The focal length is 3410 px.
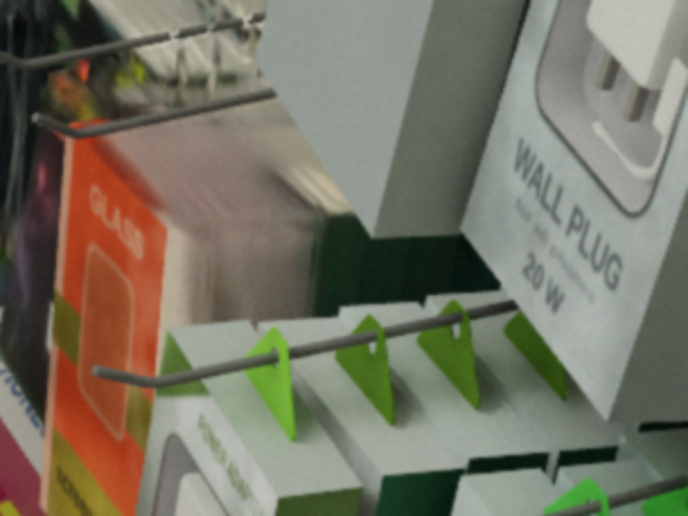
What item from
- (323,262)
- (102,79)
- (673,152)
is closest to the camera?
(673,152)

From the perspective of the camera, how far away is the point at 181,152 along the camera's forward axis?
1.121 metres

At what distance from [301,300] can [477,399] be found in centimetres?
13.3

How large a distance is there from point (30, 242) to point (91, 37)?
0.256 feet

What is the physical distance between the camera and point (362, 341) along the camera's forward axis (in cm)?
100.8

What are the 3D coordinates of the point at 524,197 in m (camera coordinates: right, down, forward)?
(0.048, -0.016, 0.898)

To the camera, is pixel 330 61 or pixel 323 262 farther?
pixel 323 262

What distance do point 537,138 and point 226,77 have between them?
34.8cm

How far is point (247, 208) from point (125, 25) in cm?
14.4

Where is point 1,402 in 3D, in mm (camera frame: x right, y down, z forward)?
(-144, 60, 1435)

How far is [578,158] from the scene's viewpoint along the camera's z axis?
0.873 metres

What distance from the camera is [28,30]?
50.52 inches

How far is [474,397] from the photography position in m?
1.017

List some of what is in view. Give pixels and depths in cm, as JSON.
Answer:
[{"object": "charger box", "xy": [684, 165], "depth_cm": 82.8}]

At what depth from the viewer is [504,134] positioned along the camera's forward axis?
0.908 meters

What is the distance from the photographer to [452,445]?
3.283ft

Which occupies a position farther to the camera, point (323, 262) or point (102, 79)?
point (102, 79)

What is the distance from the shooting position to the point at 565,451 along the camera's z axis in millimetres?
1001
